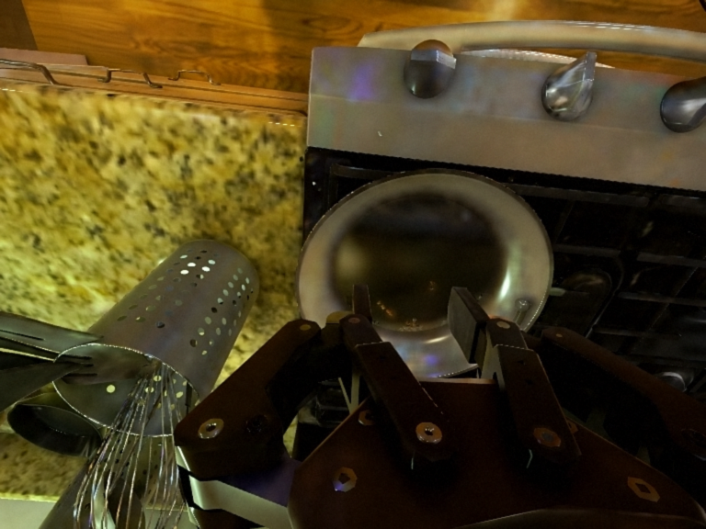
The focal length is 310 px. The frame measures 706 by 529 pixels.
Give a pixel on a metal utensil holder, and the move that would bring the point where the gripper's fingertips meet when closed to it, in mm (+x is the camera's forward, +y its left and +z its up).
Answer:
[218,264], offset (187, 183, 20)

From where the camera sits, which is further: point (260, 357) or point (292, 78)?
point (292, 78)

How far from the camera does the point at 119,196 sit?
36.7cm

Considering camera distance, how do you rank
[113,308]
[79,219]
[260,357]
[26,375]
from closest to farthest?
[260,357], [26,375], [113,308], [79,219]

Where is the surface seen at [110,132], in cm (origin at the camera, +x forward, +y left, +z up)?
(33.1, 25.7, 14.0)

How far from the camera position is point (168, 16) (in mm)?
1005

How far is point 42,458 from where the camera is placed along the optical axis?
1.924 ft

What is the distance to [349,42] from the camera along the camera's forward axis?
1.026 meters

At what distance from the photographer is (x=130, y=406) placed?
0.299 m

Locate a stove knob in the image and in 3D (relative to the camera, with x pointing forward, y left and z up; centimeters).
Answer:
(558, 94), at (29.1, -19.2, 15.9)

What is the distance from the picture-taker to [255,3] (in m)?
0.982

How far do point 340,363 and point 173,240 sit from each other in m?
0.360

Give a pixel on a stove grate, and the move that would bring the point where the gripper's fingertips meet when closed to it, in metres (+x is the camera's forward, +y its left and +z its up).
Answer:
[635, 334], offset (0.249, -0.349, -0.074)

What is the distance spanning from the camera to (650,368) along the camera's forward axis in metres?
0.502

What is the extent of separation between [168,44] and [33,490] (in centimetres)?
124.0

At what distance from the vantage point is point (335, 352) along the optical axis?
114 millimetres

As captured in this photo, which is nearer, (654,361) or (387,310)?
(387,310)

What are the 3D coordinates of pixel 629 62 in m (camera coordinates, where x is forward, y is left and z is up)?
(1.031, -0.915, 0.668)

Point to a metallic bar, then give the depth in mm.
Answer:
(512, 39), 338 mm

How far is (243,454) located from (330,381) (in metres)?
0.437

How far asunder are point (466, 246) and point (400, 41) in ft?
0.781
